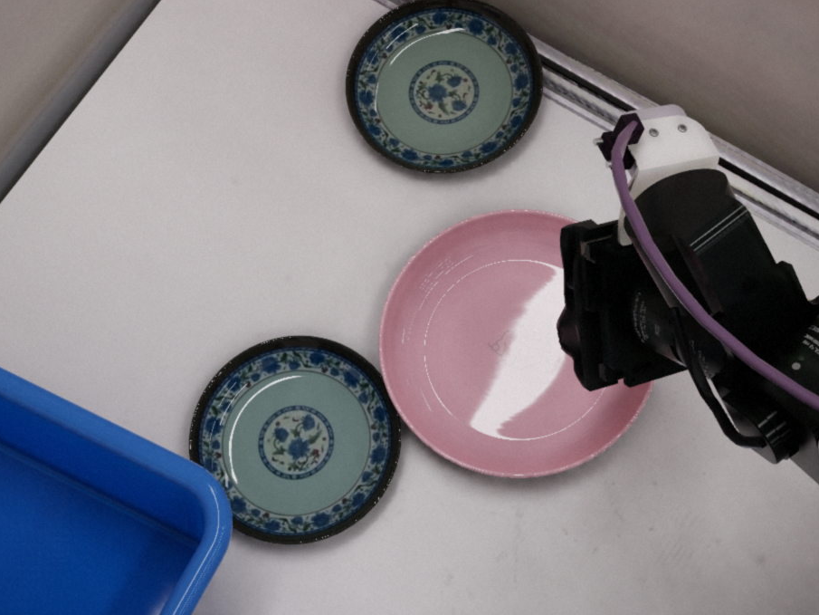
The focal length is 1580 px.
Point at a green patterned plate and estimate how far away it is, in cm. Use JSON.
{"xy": [435, 104], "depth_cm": 121.4}
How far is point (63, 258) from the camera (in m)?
1.20
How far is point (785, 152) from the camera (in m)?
1.20
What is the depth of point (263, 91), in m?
1.23
